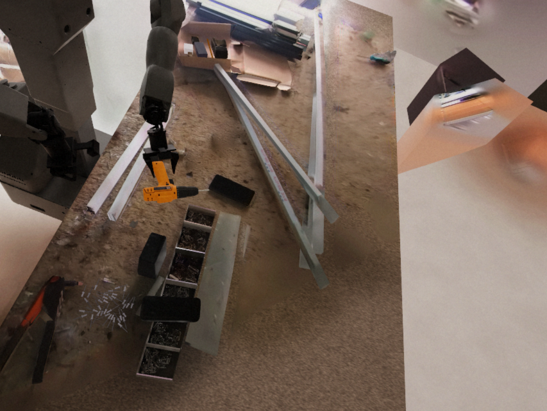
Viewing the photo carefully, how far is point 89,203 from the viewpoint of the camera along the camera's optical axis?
1.213 meters

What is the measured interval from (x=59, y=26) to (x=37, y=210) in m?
1.121

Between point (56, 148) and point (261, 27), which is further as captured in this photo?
point (261, 27)

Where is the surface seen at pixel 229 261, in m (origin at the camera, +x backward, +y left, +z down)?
(-1.231, 0.146, 0.188)

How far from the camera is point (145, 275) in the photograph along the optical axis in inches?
45.62

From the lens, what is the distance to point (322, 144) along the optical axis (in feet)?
5.302

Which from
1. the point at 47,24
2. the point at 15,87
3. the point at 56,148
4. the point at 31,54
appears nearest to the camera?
the point at 56,148

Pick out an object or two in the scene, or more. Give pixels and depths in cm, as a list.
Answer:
- long grey aluminium profile (328, 208): 138.8 cm
- black case (169, 313): 107.6 cm
- long grey-green slab (227, 222): 130.6 cm
- yellow cordless drill (165, 189): 130.6 cm

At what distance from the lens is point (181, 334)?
111.0 centimetres

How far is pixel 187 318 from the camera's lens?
42.52 inches

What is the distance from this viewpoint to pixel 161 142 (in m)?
1.271

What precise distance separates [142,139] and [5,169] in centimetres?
78.4

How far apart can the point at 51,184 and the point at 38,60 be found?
2.424 feet

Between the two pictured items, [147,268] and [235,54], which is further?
[235,54]

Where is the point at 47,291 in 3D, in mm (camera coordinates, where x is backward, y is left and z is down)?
(-1069, 649, 248)

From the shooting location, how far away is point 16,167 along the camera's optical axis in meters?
1.711

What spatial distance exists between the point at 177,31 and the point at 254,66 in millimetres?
580

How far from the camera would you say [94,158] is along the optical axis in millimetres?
1866
